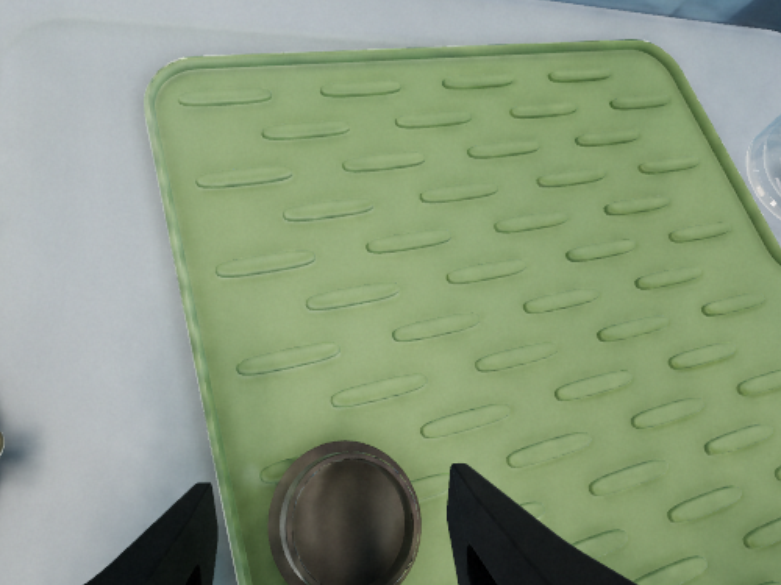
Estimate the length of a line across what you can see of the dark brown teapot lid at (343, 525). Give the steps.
Actual span: about 5.0 cm
Endpoints: (267, 525), (421, 525)
Span in the image = 421 - 267 = 154 px
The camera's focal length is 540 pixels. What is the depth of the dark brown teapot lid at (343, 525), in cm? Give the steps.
Depth = focal length * actual span / span in the image = 540 * 5.0 / 154 = 17.5 cm
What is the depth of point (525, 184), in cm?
26.5
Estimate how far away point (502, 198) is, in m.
0.259
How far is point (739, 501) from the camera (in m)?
0.239
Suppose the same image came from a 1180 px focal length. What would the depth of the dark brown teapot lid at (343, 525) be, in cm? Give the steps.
Depth = focal length * actual span / span in the image = 1180 * 5.0 / 154 = 38.3 cm
